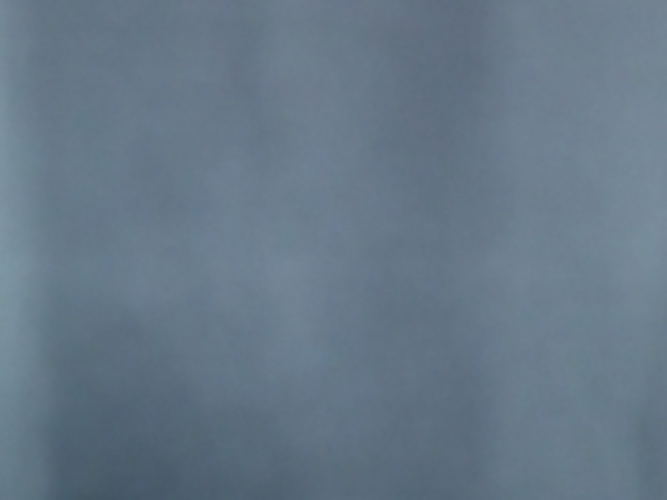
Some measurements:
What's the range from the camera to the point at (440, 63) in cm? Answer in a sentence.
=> The point at (440, 63) sits about 12.3cm away.
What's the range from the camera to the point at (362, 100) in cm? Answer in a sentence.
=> The point at (362, 100) sits about 12.3cm away.
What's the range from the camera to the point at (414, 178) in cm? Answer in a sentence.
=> The point at (414, 178) sits about 12.4cm away.
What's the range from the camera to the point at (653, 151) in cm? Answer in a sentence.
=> The point at (653, 151) sits about 12.5cm away.
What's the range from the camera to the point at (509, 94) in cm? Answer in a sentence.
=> The point at (509, 94) sits about 12.3cm away.
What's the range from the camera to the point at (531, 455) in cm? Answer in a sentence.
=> The point at (531, 455) sits about 12.9cm away.
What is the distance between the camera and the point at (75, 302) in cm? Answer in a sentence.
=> It's roughly 12.4cm from the lens.
